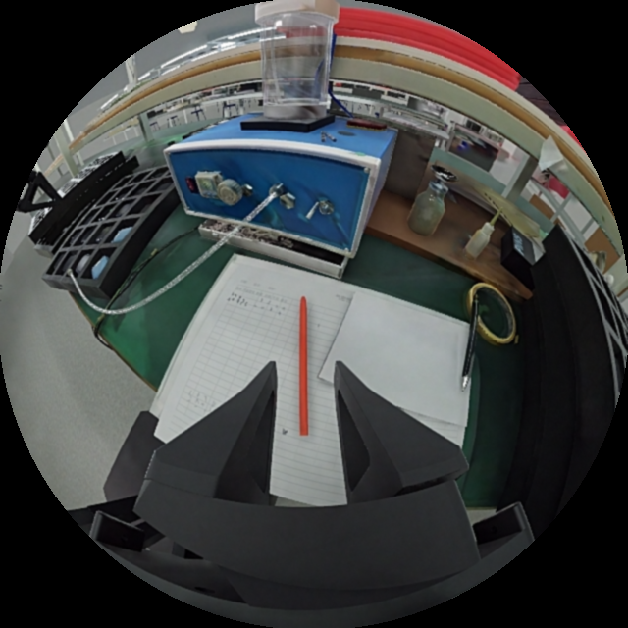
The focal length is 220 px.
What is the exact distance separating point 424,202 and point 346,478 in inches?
11.72

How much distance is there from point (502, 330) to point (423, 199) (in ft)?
0.69

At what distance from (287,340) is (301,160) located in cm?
16.0

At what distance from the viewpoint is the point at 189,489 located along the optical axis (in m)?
0.03

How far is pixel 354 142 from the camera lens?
151mm

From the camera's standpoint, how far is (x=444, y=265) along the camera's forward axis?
26.1cm

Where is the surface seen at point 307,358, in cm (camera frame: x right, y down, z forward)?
(-0.6, 4.1, 19.5)

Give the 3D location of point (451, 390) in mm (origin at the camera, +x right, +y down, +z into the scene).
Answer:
(139, 77, 180)

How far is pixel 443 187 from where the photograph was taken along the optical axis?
8.23 inches

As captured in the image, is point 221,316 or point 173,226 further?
point 173,226

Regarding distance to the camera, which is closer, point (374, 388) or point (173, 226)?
point (374, 388)

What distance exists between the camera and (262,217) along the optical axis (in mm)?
216

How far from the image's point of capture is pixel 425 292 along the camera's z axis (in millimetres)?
242

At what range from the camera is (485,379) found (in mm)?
190

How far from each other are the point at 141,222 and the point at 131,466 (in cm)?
87.8

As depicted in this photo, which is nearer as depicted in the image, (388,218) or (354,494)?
(354,494)

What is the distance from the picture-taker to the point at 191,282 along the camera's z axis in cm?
23.4
